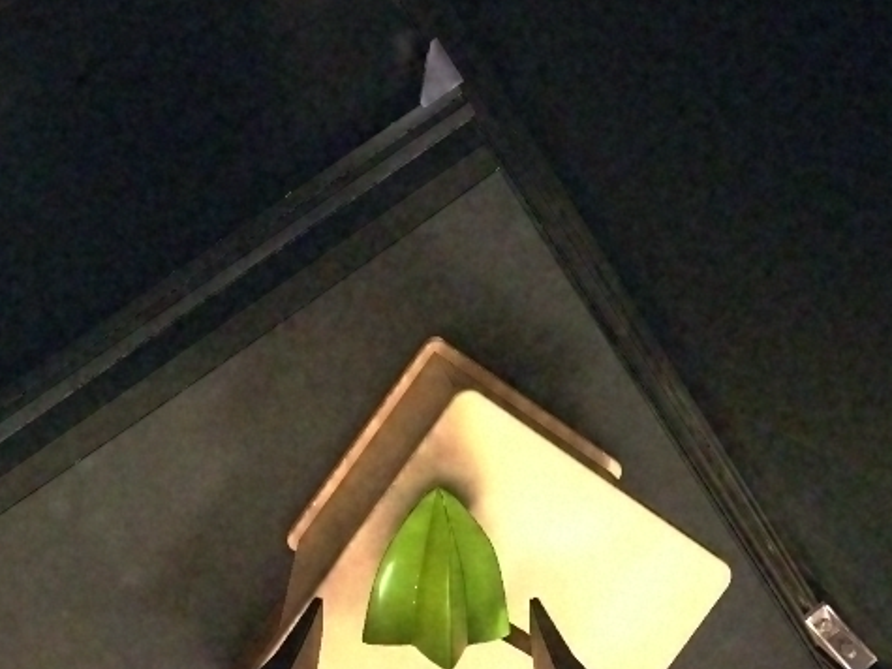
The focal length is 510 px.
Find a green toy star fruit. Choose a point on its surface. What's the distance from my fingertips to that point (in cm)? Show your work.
Where the fingertips would meet: pixel (426, 614), depth: about 17.1 cm
Green toy star fruit: pixel (455, 592), depth: about 16.4 cm
Ahead = object depth - fingertip depth = 16.4 - 17.1 = -0.7 cm
Right of the fingertips: about 0.9 cm
Down from the fingertips: about -1.2 cm
Straight-line distance = sqrt(ahead^2 + right^2 + down^2) = sqrt((-0.7)^2 + 0.9^2 + (-1.2)^2) = 1.7 cm
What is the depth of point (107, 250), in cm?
27.5
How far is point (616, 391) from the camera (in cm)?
32.4
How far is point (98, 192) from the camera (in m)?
0.271
